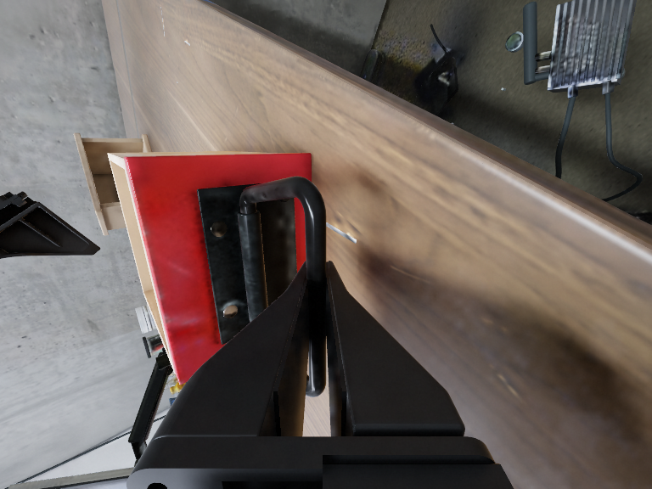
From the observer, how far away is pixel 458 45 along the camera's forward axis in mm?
882

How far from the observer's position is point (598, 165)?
698 millimetres

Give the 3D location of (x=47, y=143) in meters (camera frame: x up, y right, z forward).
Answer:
(0.272, -0.746, 0.739)

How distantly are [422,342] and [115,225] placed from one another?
664mm

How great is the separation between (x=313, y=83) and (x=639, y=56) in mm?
907

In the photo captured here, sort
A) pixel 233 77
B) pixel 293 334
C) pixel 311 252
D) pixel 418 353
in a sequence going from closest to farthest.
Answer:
pixel 293 334 → pixel 311 252 → pixel 418 353 → pixel 233 77

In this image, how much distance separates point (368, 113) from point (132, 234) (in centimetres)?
19.6

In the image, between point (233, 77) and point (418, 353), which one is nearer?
point (418, 353)

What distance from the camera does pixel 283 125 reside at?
175 mm

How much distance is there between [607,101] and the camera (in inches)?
15.90

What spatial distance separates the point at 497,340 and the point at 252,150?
19.8cm

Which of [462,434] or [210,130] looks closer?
[462,434]

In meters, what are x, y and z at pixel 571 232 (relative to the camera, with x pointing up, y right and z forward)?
(0.003, 0.069, 0.077)

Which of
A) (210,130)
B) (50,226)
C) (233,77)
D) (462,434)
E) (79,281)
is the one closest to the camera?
(462,434)

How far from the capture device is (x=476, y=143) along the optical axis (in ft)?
0.33

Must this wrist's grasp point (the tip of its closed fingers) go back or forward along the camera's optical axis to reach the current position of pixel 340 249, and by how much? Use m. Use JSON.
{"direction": "forward", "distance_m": 0.034}

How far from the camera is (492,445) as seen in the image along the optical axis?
110 millimetres

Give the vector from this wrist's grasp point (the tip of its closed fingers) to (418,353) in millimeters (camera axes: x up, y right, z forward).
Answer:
(-39, 46, 5)

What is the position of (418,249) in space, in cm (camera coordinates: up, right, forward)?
(-0.2, 3.9, 11.8)

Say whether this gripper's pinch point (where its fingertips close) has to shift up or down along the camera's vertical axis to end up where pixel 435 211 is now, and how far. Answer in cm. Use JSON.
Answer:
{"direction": "up", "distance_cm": 2.6}

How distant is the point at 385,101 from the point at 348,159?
0.102 ft

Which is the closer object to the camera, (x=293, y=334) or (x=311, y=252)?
(x=293, y=334)

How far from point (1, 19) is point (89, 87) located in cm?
16.6

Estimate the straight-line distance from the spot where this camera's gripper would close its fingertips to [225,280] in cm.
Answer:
5.3

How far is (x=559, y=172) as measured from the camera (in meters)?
0.46

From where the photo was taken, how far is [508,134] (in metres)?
0.83

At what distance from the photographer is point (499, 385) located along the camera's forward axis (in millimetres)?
103
